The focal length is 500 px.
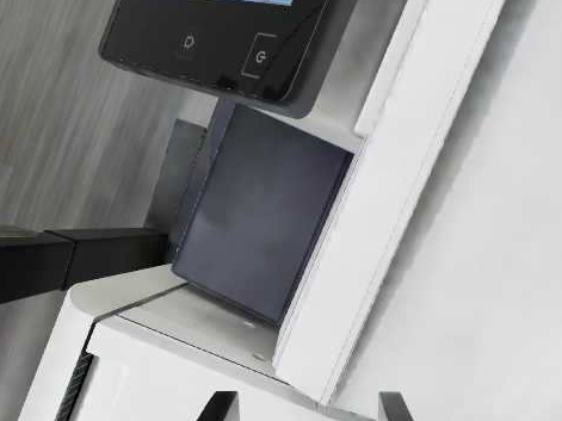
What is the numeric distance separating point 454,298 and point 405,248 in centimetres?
3.7

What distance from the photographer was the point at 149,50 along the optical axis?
0.31 m

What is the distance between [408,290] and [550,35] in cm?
14.9

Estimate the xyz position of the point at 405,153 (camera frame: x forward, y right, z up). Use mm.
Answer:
(231, 58, 25)

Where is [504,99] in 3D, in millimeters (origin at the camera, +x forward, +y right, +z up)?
(255, 116, 55)

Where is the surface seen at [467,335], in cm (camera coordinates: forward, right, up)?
(24.4, 9.7, -6.6)

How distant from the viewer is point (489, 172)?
9.94 inches

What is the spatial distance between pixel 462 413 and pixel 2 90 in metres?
1.41

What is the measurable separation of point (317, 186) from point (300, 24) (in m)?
0.21

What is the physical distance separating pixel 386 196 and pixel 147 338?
0.556ft

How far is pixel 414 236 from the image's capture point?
24.9cm

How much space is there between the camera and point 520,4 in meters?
0.26

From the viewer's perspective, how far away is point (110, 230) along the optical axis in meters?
0.96

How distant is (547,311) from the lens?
0.24m

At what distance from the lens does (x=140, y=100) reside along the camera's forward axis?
1324 millimetres

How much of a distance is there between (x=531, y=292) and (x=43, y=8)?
4.623 feet

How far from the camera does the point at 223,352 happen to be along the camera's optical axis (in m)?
0.33

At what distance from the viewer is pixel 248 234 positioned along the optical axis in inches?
17.71
